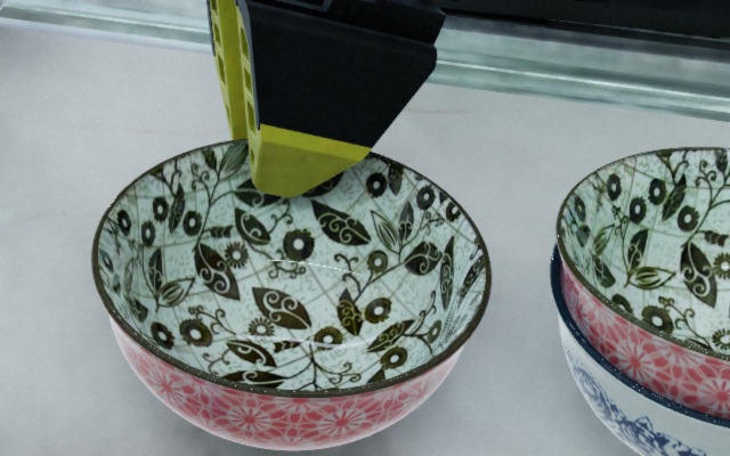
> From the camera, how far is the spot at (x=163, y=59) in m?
0.752
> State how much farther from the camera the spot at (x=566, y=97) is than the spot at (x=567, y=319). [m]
0.202
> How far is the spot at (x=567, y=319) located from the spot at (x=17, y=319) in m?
0.185
